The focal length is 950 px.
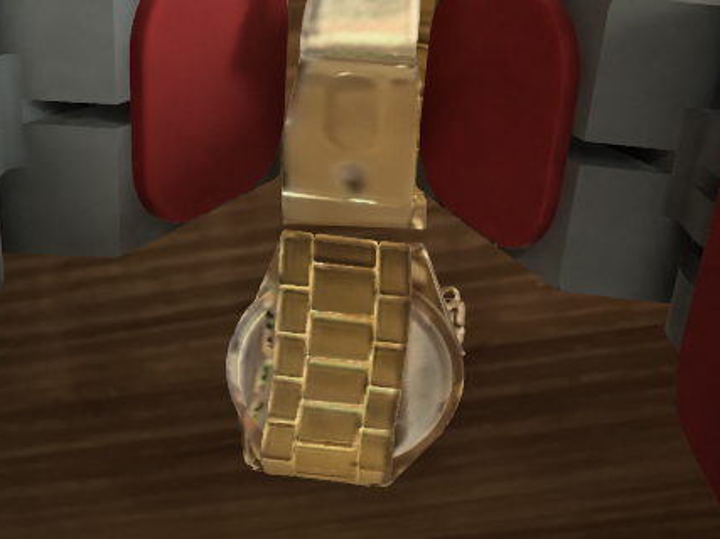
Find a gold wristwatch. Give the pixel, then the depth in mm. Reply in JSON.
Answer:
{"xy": [307, 378], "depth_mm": 162}

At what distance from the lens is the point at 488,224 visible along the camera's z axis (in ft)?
0.39

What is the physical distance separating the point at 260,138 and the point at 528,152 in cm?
3.8

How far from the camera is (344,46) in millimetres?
112

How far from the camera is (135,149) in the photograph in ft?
0.35

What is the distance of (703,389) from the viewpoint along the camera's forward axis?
78mm

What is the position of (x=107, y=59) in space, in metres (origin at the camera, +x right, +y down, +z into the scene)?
(-0.027, -0.022, 0.101)

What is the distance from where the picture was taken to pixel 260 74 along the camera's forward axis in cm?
12.4

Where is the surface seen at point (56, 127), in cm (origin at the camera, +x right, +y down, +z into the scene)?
(-3.3, -1.6, 10.4)

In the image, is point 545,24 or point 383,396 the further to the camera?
point 383,396

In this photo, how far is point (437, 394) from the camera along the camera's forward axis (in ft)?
0.55

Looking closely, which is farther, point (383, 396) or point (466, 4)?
point (383, 396)

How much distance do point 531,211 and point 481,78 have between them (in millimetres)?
19

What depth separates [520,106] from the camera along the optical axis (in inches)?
4.35

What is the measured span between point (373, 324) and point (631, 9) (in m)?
0.07

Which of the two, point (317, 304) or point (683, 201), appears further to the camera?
point (317, 304)

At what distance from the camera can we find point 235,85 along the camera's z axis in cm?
11.9
